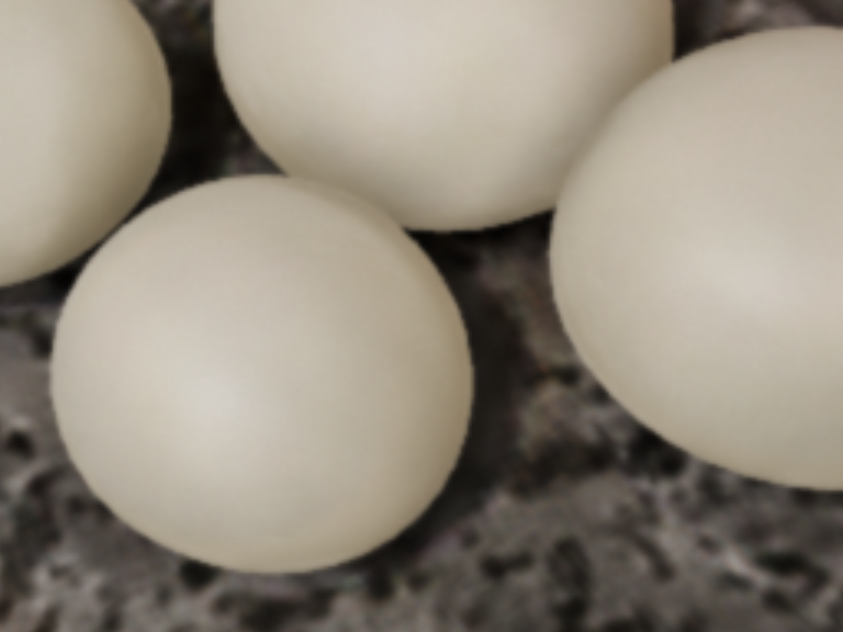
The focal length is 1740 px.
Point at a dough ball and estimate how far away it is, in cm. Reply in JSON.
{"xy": [828, 281], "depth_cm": 19.8}
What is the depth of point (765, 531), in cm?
22.2
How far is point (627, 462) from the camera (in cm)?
22.9
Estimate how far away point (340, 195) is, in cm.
22.3
